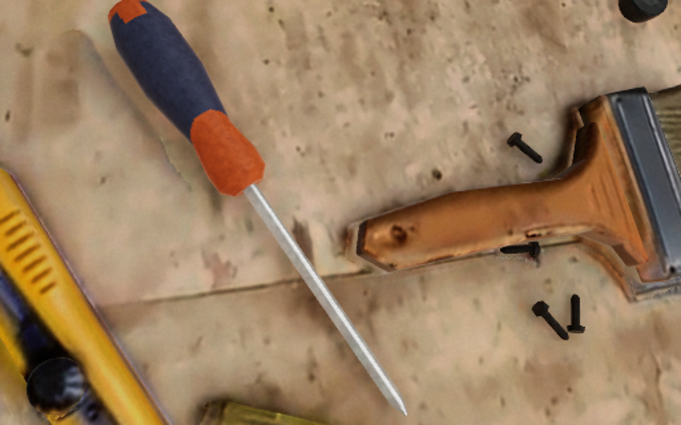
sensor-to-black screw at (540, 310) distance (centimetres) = 24
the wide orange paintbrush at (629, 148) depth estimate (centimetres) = 25
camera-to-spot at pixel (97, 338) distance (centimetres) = 20
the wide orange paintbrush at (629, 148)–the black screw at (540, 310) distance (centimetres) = 9
